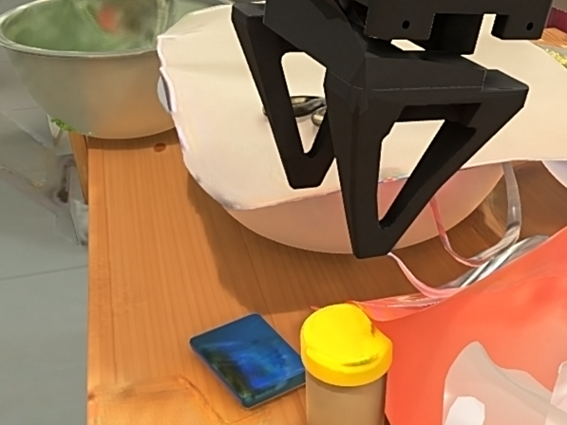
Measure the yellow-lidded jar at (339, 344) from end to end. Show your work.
Real span ≈ 4.3 cm
Edge pixels: (301, 344), (392, 344)
Span in the image = 392 - 301 = 91 px
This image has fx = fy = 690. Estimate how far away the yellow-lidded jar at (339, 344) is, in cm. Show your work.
Depth = focal length × real span / span in the image = 690 × 4.3 / 91 = 32.6 cm
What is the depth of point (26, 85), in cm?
62.2
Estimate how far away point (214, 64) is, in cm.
49.2
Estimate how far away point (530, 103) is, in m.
0.438
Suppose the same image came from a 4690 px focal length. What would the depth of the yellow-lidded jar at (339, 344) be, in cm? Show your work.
Depth = focal length × real span / span in the image = 4690 × 4.3 / 91 = 221.6 cm
